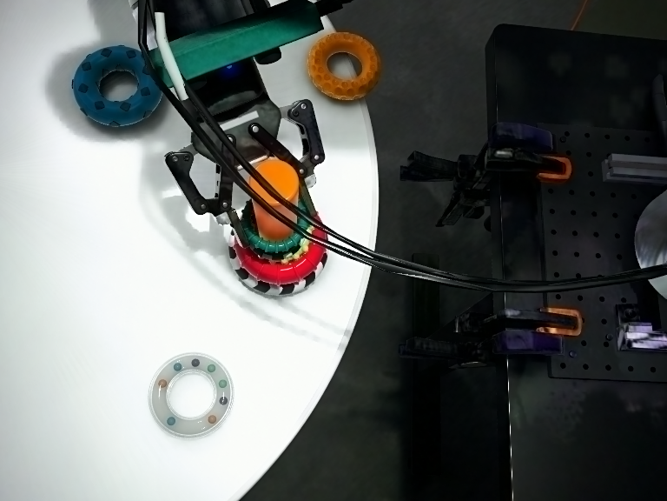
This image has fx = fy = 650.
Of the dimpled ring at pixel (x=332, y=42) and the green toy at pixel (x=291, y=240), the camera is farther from the dimpled ring.
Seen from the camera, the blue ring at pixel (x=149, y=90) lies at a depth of 71.4 centimeters.
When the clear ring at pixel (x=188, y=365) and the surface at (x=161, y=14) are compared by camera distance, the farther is the clear ring at pixel (x=188, y=365).
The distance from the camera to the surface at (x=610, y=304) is 72.2 centimeters.
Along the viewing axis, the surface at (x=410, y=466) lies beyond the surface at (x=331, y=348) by 96.1 centimeters.
